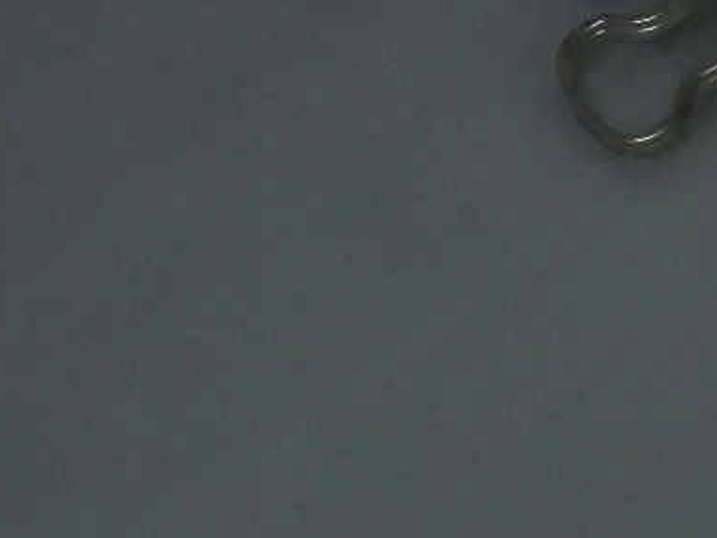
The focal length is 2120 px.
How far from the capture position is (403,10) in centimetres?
16.7

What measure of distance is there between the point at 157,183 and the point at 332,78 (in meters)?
0.016

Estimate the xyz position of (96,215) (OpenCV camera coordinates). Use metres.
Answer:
(-0.019, -0.004, 0.156)

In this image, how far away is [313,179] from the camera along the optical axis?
6.14 inches

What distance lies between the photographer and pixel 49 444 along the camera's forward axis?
0.142 metres

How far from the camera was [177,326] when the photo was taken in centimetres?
14.8

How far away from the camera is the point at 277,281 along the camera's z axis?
150 millimetres

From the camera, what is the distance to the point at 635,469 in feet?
0.443

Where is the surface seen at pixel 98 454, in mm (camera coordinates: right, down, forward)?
(-17, 12, 141)

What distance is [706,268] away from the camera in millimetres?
146

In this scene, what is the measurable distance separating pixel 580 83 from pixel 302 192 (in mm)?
23

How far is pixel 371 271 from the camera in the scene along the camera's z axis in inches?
5.88

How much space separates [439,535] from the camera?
13.4 centimetres

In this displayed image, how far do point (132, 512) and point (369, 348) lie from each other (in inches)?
0.77

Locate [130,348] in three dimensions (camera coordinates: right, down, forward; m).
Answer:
(-0.016, 0.005, 0.147)
